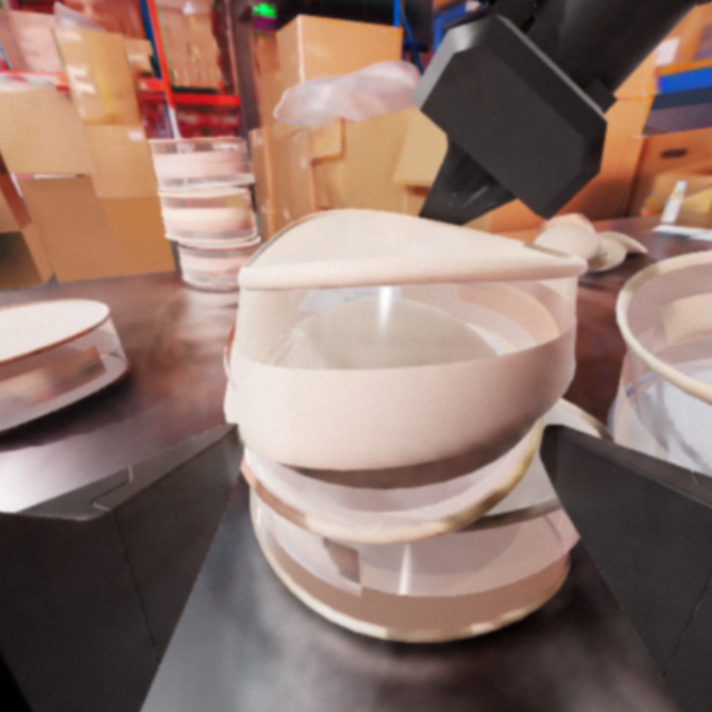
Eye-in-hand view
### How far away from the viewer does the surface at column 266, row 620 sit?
13.6 cm

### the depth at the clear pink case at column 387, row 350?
8.1 cm

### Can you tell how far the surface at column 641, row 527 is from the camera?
7.2 cm

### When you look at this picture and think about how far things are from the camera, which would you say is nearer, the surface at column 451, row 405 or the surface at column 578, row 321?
the surface at column 451, row 405

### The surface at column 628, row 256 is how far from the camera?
71.9 cm

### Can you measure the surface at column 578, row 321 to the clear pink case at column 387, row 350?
41.9 cm

